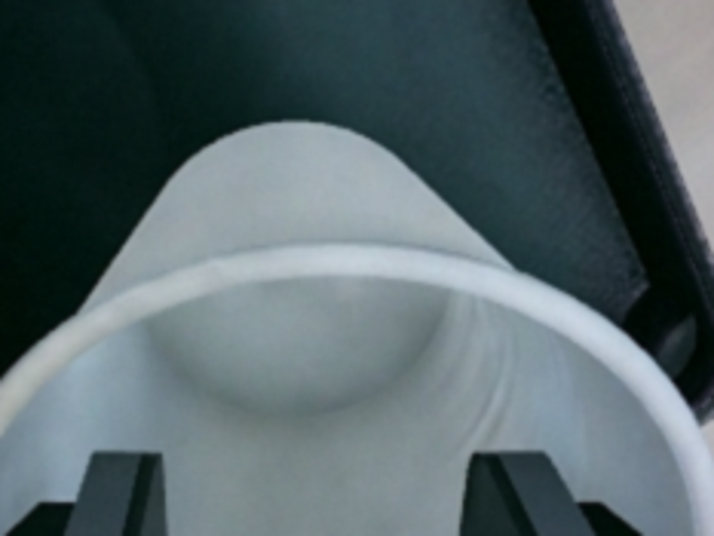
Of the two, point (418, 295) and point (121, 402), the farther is point (418, 295).
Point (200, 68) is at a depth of 0.196 m.
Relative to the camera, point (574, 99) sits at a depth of 0.207 m.
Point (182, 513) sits 0.126 m from the camera.
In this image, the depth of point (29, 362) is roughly 0.065 m.
